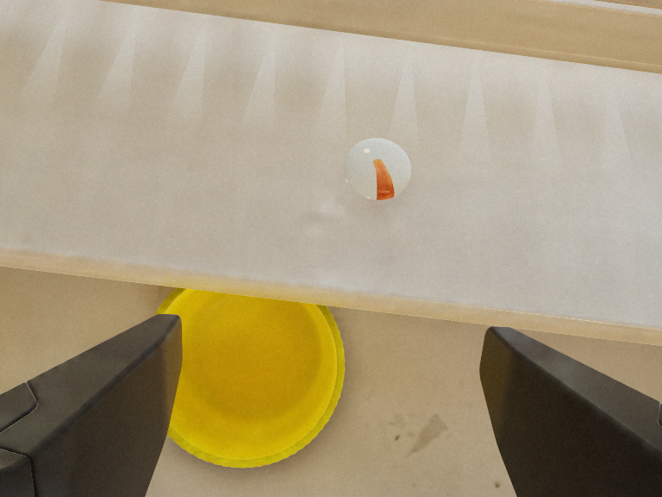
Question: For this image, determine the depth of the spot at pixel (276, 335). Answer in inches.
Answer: 8.2in

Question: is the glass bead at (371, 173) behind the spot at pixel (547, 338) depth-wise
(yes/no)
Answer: no

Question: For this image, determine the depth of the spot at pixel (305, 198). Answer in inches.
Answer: 6.4in

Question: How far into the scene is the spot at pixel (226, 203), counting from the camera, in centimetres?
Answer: 15.9cm

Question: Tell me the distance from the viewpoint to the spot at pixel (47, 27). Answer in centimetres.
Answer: 17.5cm

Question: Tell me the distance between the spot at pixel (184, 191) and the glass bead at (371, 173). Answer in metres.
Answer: 0.049m

